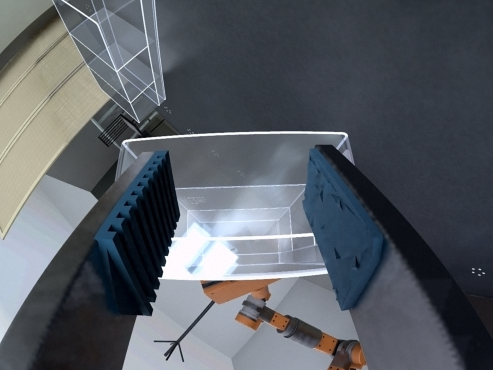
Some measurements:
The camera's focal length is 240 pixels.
Relative to the gripper's current aim, how far over and up or down is the clear plastic box @ (85, 3)? No need to be exact. Don't use digits.
left: twelve centimetres and up: ten centimetres
